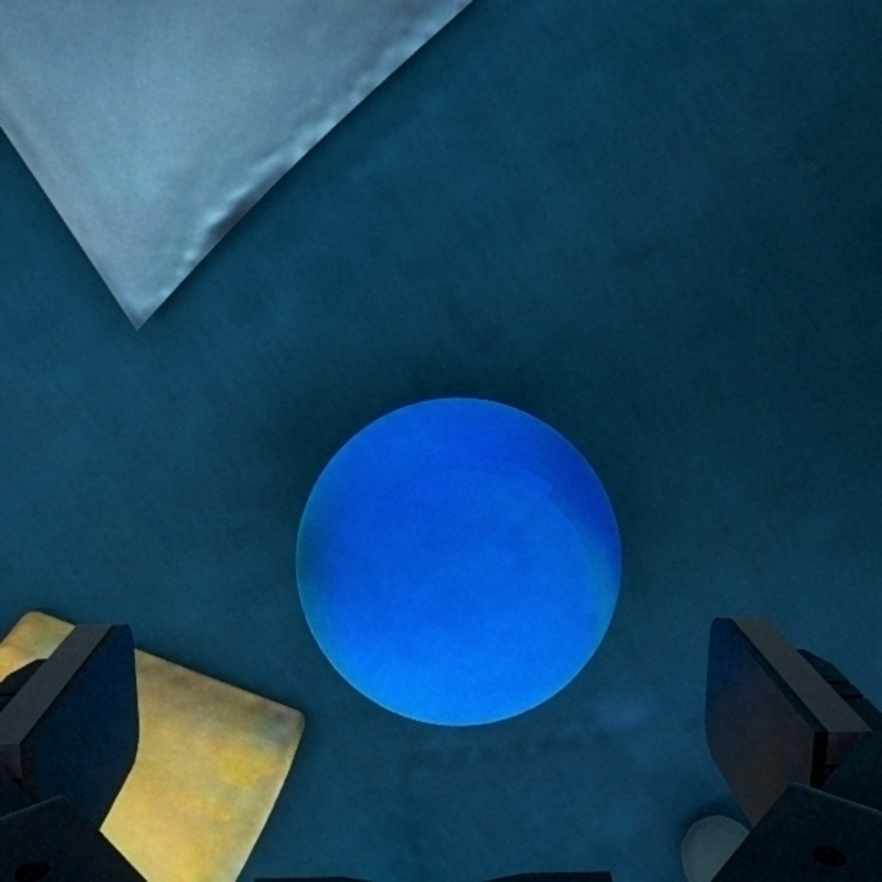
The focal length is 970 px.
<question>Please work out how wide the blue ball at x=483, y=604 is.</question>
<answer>6.0cm</answer>
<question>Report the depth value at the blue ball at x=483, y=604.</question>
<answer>16.1cm</answer>
